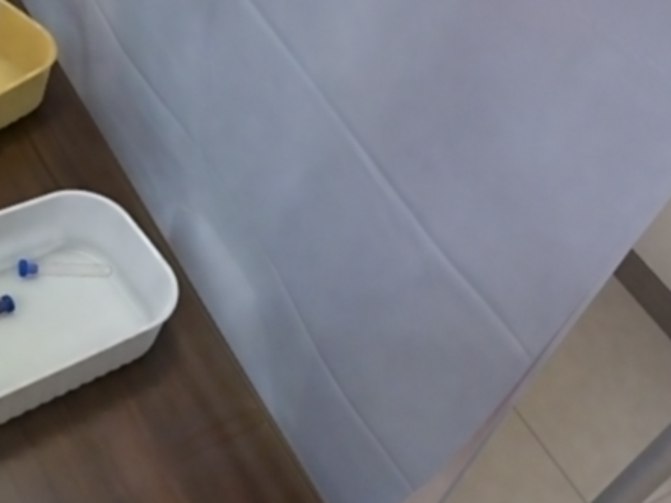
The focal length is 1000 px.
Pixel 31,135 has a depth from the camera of 101 cm.
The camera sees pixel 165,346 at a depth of 89 cm.
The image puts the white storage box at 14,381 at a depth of 82 cm.
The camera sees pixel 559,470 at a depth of 188 cm.
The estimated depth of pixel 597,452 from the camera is 194 cm.
